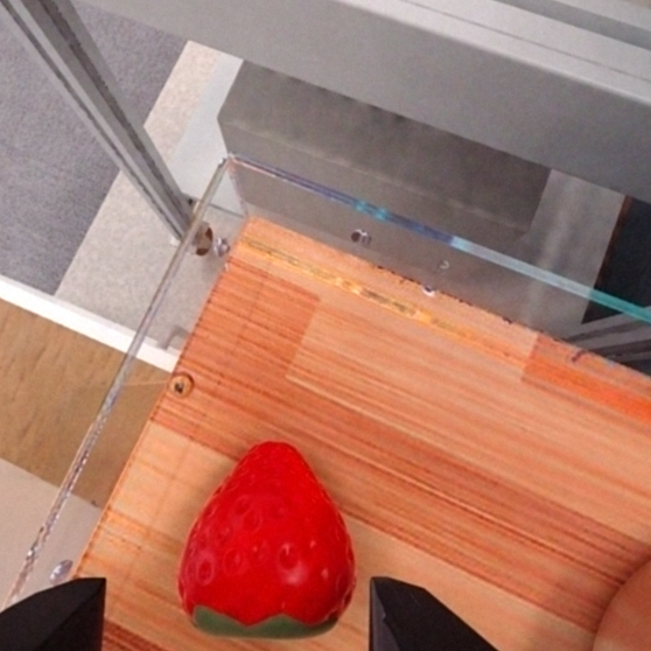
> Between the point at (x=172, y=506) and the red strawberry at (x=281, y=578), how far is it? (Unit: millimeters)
54 mm
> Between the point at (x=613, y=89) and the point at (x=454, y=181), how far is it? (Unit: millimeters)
232 mm
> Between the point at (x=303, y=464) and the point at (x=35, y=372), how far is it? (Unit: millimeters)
232 mm
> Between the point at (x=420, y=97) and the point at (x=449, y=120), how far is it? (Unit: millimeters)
19 mm
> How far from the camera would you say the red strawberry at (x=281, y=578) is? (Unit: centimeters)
5.6 cm
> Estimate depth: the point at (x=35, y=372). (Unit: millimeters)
205 mm
